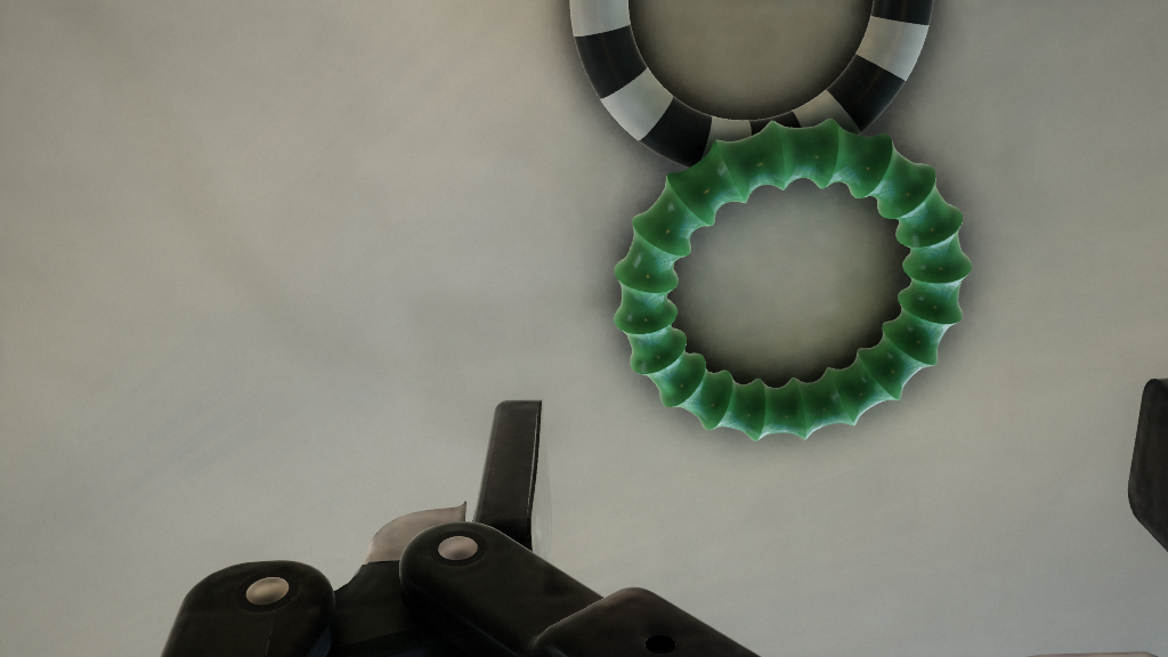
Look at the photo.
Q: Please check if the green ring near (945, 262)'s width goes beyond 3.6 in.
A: no
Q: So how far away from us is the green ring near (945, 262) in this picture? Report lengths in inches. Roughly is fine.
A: It's about 7 in away.
